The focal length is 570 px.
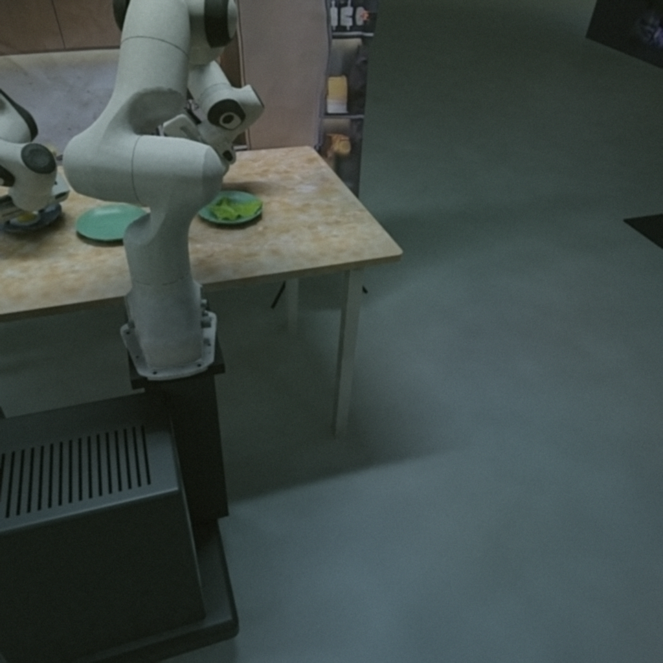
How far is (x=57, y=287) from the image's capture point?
4.145ft

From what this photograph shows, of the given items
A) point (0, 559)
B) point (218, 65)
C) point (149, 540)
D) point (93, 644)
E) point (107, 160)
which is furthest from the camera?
point (218, 65)

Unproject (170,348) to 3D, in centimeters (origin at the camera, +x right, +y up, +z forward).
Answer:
(-29.0, -3.0, 103.4)

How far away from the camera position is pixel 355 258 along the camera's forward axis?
4.667 feet

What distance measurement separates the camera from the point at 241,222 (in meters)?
1.49

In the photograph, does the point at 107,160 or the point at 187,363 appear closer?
the point at 107,160

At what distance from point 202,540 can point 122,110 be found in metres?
1.05

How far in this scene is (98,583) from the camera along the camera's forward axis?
1.08 m

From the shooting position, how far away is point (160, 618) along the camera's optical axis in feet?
4.08

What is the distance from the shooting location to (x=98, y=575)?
1068 millimetres

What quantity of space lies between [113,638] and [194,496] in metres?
0.34

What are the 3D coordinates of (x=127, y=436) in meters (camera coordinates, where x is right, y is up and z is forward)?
(-0.383, -0.197, 1.075)

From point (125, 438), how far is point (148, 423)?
5.1 centimetres

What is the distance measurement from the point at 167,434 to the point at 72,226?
2.265ft

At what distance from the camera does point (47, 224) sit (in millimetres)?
1460

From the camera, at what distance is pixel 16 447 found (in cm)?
104.2

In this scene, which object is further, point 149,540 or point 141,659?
point 141,659
